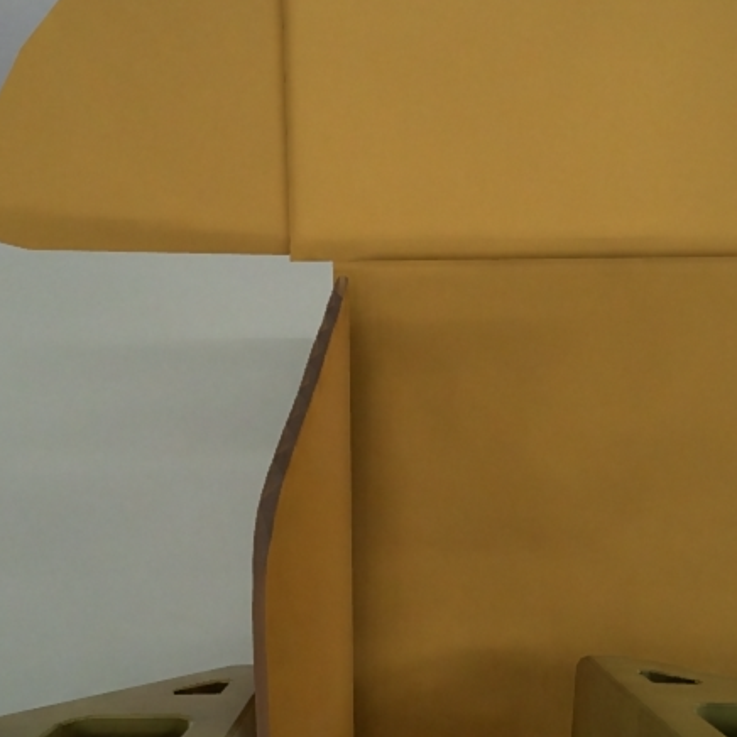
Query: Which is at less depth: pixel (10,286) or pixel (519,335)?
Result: pixel (519,335)
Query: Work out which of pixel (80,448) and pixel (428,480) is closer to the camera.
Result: pixel (428,480)
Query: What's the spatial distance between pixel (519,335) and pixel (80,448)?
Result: 0.198 m
